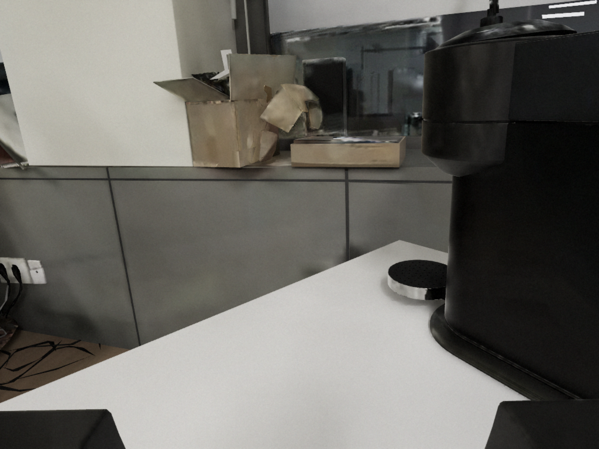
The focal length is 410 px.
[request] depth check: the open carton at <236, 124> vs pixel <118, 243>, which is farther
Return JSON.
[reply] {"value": "pixel <118, 243>"}
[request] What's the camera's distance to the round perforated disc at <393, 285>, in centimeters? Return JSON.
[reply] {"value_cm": 52.0}
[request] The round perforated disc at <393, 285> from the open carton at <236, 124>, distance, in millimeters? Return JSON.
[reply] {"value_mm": 918}
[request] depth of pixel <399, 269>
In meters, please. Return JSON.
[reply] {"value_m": 0.549}
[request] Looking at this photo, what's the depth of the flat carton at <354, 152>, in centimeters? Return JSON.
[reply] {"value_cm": 120.0}
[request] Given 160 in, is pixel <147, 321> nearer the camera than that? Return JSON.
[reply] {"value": true}
